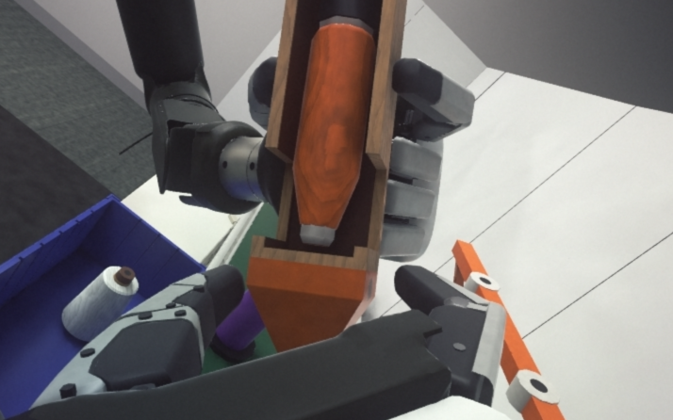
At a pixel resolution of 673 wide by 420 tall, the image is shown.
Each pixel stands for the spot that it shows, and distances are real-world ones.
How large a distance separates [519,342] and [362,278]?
210 millimetres

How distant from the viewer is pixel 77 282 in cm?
78.6

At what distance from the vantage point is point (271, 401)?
7.6 cm

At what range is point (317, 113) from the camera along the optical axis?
17.7 centimetres

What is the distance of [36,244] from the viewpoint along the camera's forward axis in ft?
2.05

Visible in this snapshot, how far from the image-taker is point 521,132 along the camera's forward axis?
1.33m

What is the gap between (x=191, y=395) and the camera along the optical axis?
0.254ft

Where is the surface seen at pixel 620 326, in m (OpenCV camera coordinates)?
(0.353, 0.145, 0.586)

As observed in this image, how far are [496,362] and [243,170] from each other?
0.24m

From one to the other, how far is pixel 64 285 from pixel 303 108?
2.432ft

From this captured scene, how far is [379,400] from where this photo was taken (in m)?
0.08

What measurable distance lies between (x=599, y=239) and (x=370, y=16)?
0.71 metres

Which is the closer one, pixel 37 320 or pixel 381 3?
pixel 381 3

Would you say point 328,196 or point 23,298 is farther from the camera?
point 23,298

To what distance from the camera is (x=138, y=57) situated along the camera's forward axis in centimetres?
51.1

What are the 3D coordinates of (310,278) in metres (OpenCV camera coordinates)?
(-0.009, 0.024, 0.167)

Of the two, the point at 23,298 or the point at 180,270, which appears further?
the point at 180,270

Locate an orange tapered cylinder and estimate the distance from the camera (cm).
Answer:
(349, 78), 17.8 cm

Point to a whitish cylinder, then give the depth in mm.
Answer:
[100, 314], 687 mm
